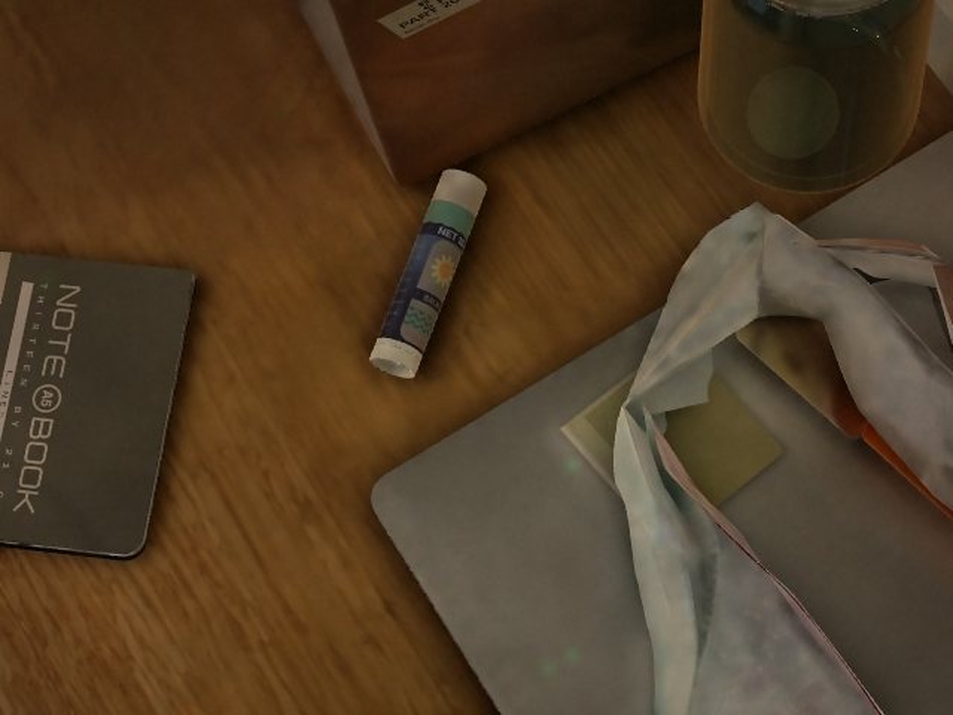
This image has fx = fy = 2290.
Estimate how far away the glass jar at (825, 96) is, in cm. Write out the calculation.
Physical size ≈ 9.5 cm
Edge pixels: (698, 96), (921, 96)
Size in the image = 921 - 698 = 223 px
Distance = focal length × physical size / size in the image = 2290 × 9.5 / 223 = 97.6 cm
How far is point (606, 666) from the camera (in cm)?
92.7
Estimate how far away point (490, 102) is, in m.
0.993
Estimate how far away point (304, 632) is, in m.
0.962
